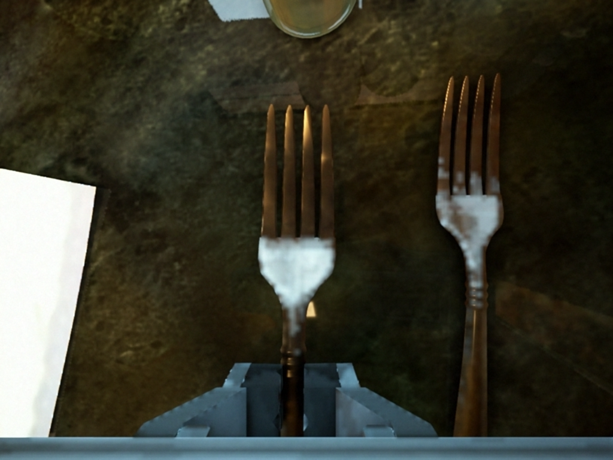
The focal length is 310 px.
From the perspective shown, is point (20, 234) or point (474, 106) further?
point (20, 234)

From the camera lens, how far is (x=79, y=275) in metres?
0.159

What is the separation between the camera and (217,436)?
7.0 centimetres

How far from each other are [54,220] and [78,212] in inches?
0.61

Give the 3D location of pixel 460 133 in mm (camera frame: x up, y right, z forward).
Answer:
(39, 63, 128)

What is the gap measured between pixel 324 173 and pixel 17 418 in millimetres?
208

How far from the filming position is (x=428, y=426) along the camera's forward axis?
6.1 cm

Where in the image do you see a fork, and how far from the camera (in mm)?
[302,277], 97 mm

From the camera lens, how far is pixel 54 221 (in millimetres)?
162

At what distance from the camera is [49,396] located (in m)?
0.162

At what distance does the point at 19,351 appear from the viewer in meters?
0.165

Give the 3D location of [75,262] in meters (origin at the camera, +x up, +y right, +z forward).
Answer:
(-0.017, -0.118, 0.159)

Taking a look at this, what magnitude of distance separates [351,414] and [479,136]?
0.115m

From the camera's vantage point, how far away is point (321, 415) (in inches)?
3.11

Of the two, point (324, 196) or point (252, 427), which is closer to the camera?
point (252, 427)

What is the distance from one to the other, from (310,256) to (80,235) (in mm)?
130

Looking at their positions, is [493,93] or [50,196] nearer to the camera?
[493,93]

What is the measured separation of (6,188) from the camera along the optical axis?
16.7cm
